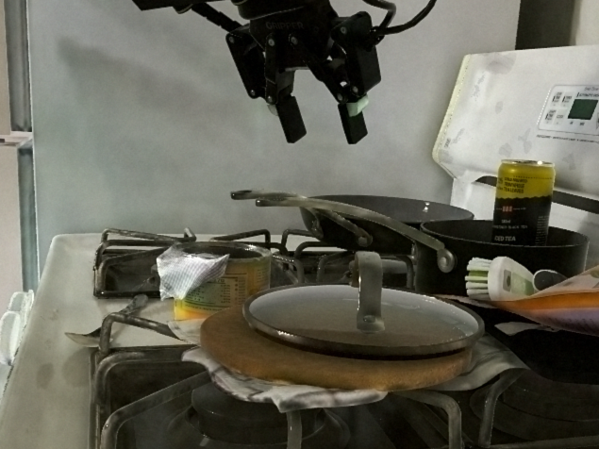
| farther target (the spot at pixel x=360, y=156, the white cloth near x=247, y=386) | the spot at pixel x=360, y=156 |
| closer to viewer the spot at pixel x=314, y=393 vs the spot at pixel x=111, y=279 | the spot at pixel x=314, y=393 |
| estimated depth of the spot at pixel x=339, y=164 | 44.8 inches |
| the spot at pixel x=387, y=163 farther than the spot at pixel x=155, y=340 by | 20.3 inches |
